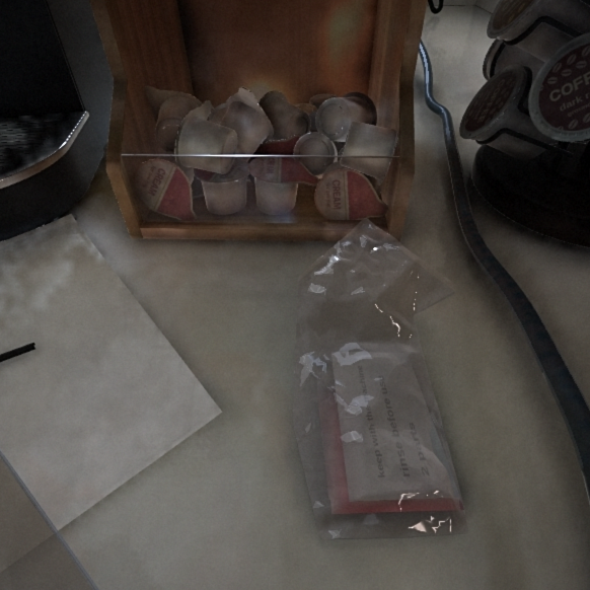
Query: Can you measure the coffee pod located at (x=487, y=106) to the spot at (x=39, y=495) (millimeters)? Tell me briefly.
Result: Around 305 millimeters, point to point.
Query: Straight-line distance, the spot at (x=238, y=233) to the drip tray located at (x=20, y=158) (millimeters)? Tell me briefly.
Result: It comes to 146 millimeters.
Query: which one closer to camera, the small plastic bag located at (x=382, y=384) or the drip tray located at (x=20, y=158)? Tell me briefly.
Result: Going with the small plastic bag.
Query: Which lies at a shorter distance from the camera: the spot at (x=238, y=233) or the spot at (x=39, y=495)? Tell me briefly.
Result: Closer: the spot at (x=39, y=495)
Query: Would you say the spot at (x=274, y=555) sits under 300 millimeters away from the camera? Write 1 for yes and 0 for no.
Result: 1
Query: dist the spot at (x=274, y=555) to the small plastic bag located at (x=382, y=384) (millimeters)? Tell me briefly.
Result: Close to 70 millimeters.
